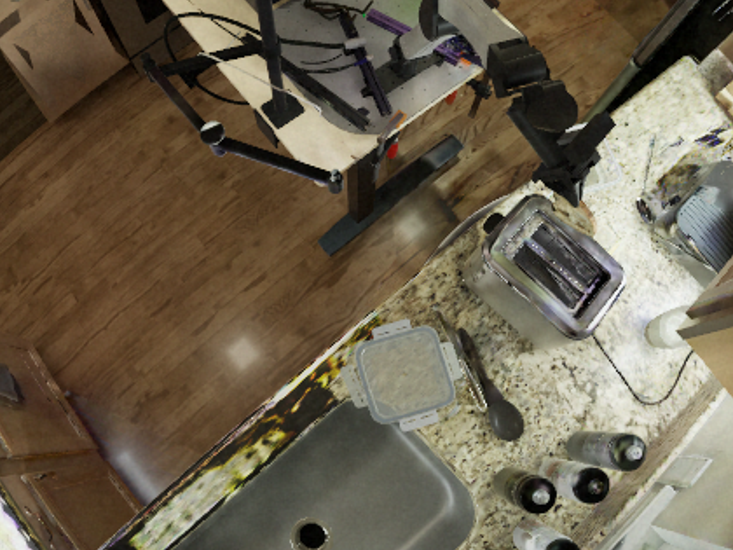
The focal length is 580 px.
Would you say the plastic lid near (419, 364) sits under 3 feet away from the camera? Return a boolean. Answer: false
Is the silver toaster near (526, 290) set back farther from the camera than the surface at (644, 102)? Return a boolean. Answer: false
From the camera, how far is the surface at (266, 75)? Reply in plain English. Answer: 4 feet, roughly.
